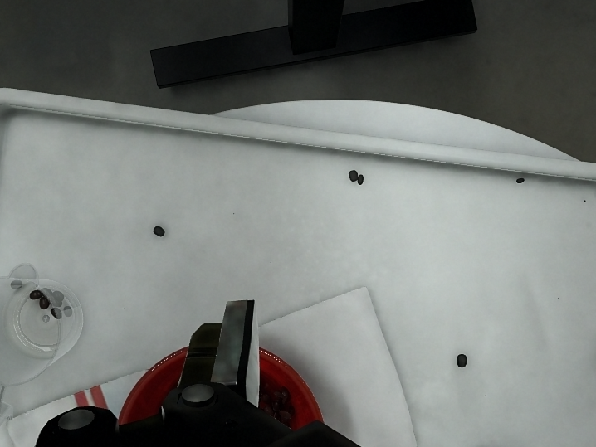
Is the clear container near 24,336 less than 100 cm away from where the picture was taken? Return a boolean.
True
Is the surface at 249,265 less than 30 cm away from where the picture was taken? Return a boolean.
False
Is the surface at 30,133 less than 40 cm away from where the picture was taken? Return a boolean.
False
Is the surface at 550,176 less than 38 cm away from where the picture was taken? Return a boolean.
False
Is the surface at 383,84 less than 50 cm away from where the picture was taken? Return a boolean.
False
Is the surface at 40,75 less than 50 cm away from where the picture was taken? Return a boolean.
False
